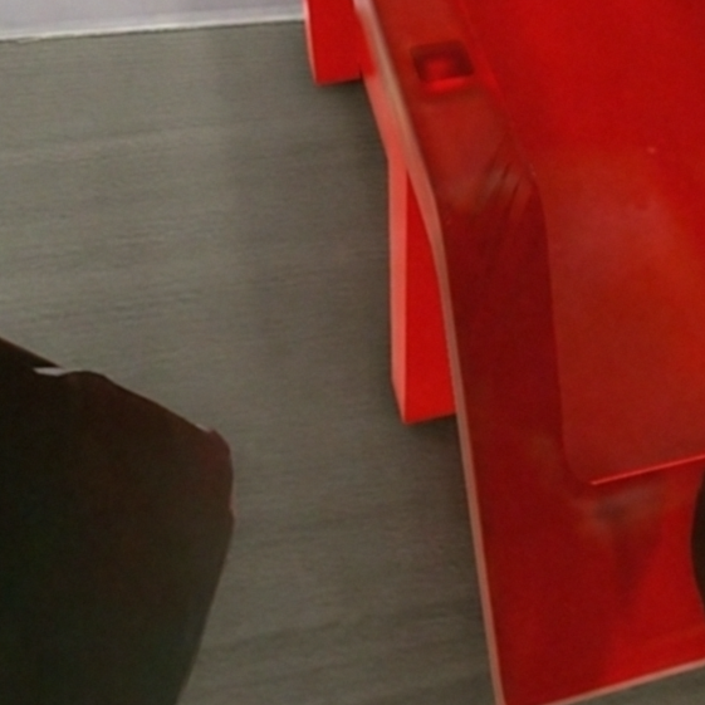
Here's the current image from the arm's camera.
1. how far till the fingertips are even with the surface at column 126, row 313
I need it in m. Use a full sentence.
In the gripper's forward direction, the gap from the tips to the surface at column 126, row 313 measures 0.078 m.
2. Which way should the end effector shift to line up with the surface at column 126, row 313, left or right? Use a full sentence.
Aligning the TCP with the surface at column 126, row 313 requires a shift to the left.
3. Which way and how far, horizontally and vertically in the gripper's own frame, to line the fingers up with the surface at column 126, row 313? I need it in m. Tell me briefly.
Move the gripper 0.062 m left and 0.026 m down.
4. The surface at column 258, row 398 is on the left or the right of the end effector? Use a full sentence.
From the hand's current position, the surface at column 258, row 398 is to the left.
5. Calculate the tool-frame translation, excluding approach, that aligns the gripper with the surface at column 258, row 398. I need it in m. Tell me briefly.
The gripper should go 0.035 m left and 0.037 m down.
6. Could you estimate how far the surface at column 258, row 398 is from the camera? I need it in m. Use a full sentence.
In this image, the depth of the surface at column 258, row 398 is roughly 0.153 m.
